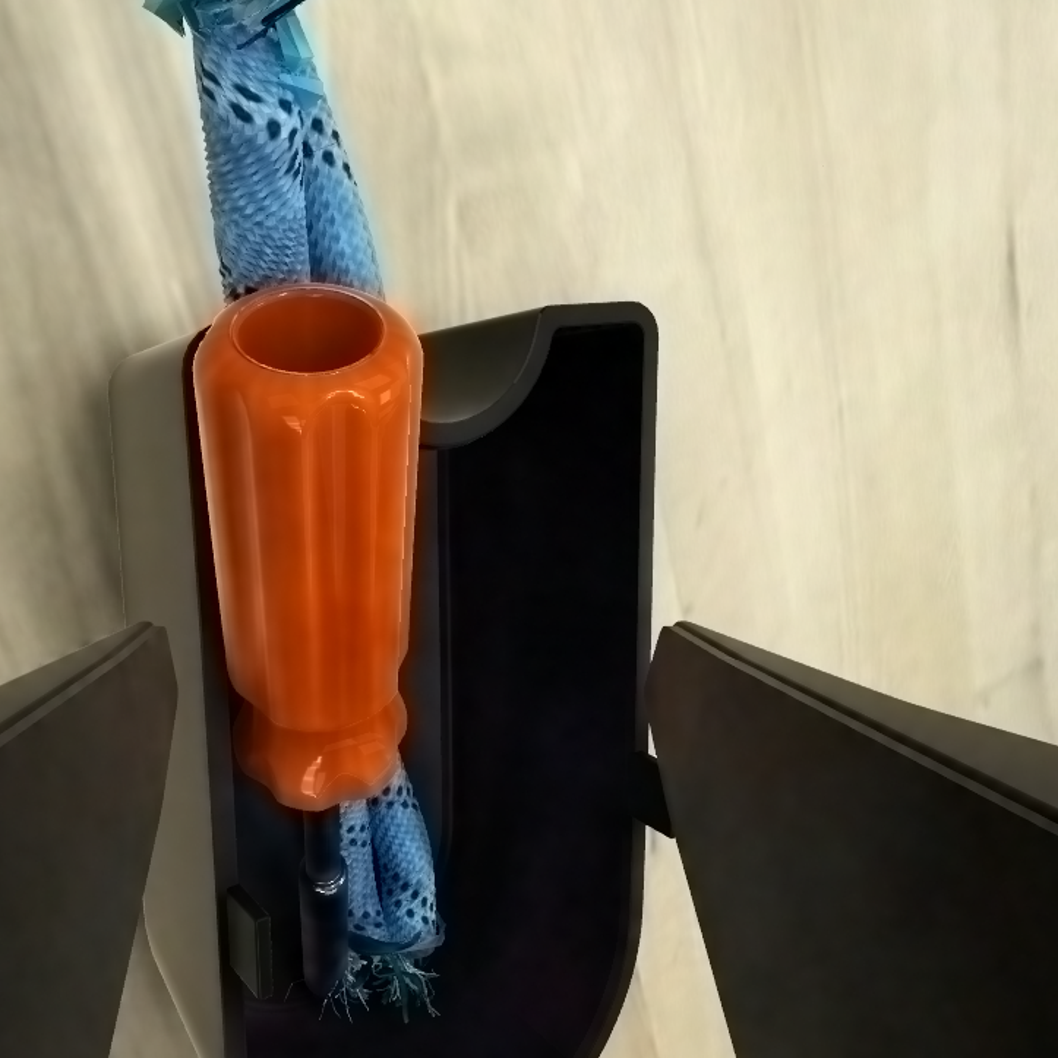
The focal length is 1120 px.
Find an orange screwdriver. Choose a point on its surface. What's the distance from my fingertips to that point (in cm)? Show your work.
Where the fingertips would meet: at (413, 654), depth ≈ 11.4 cm
Orange screwdriver: at (322, 356), depth ≈ 15.2 cm
Ahead = object depth − fingertip depth = 15.2 − 11.4 = 3.8 cm
Right of the fingertips ≈ -1.1 cm
Down from the fingertips ≈ -3.5 cm
Straight-line distance = √(ahead² + right² + down²) = √(3.8² + (-1.1)² + (-3.5)²) = 5.3 cm
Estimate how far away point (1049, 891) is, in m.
0.051
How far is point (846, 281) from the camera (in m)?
0.328
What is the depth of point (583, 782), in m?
0.240
